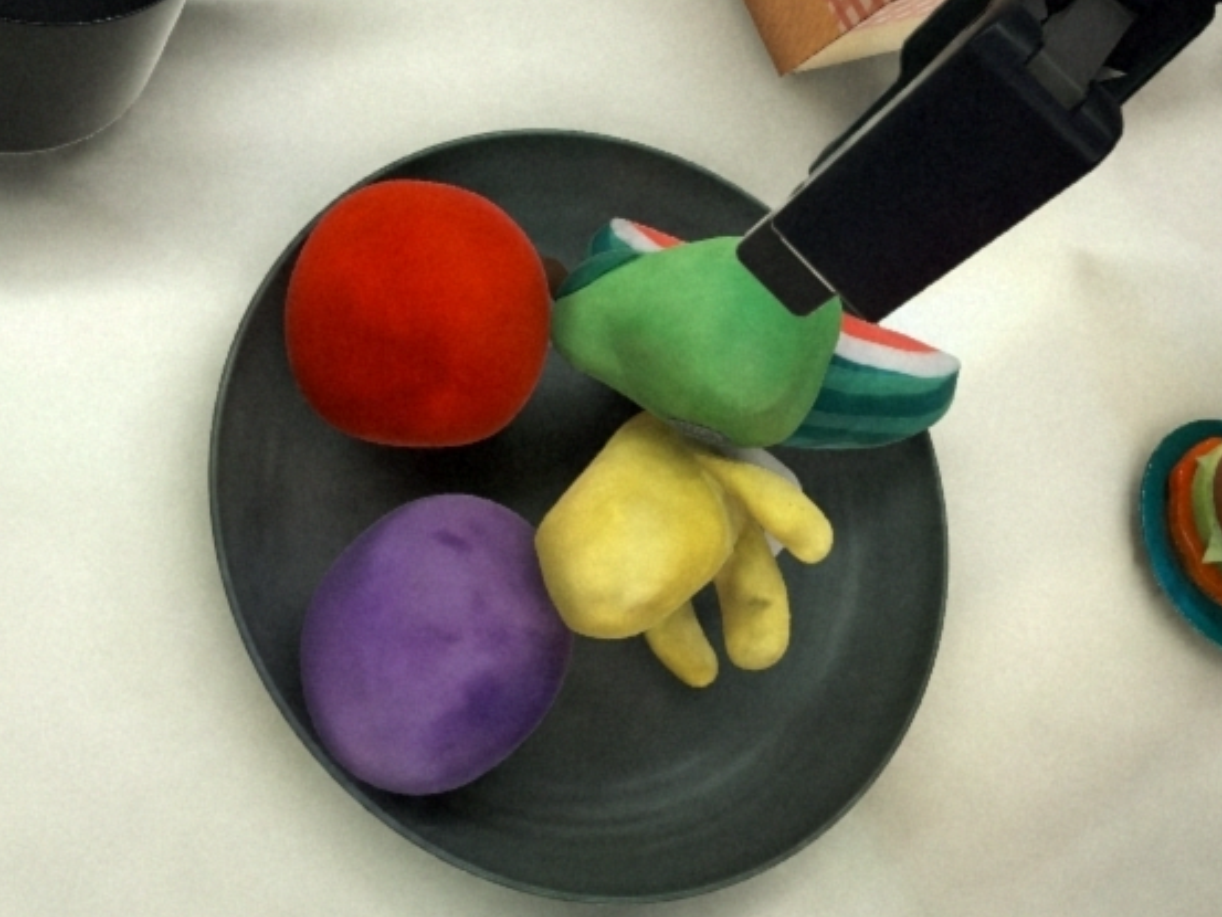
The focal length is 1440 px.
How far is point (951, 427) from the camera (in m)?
0.557
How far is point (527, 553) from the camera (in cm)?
40.4
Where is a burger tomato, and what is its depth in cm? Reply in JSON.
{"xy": [1207, 573], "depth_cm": 55.4}
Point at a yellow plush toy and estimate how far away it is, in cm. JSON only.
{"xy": [602, 540], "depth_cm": 38.5}
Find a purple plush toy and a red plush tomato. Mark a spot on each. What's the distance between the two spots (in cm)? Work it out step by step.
Purple plush toy: at (447, 582), depth ~ 38.9 cm
Red plush tomato: at (454, 350), depth ~ 39.9 cm
Gap in the image plane ~ 6.3 cm
Depth gap = 39.9 - 38.9 = 1.0 cm
Straight-line distance = sqrt(gap in the image plane**2 + depth gap**2) = sqrt(6.3**2 + 1.0**2) = 6.4 cm
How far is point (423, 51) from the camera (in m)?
0.517
